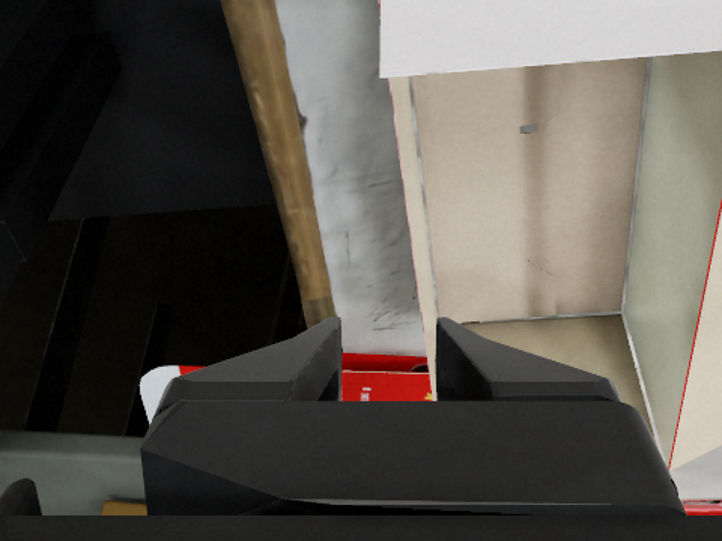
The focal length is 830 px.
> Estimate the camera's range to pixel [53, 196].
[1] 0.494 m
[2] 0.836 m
[2]
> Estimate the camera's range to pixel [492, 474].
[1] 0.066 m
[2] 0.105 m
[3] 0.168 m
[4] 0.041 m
[2]
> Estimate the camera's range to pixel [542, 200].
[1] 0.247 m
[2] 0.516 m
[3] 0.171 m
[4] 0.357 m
[4]
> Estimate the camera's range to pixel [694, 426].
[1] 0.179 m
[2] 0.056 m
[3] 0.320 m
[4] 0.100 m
[3]
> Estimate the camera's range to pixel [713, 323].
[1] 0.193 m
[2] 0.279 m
[2]
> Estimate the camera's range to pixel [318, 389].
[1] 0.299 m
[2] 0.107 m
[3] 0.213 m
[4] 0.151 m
[4]
